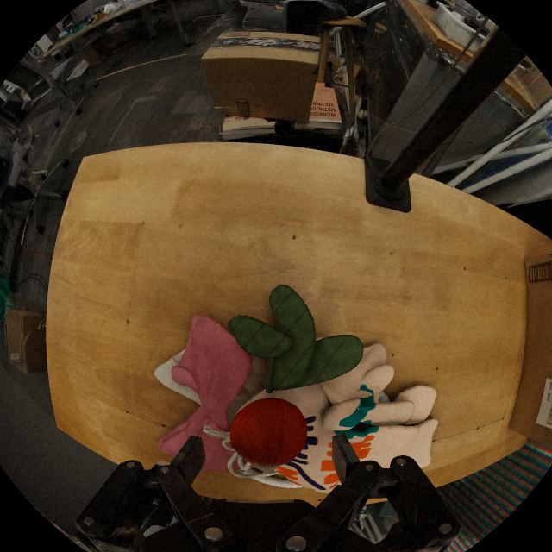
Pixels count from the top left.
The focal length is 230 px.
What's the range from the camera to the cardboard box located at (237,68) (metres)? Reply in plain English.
Approximately 0.467m.
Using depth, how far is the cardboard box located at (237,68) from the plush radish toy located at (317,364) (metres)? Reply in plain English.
About 0.744m apart.
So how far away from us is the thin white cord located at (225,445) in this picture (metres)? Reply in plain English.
It's 0.199m away.
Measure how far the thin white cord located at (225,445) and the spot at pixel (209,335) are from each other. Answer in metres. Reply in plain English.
Somewhere around 0.127m.
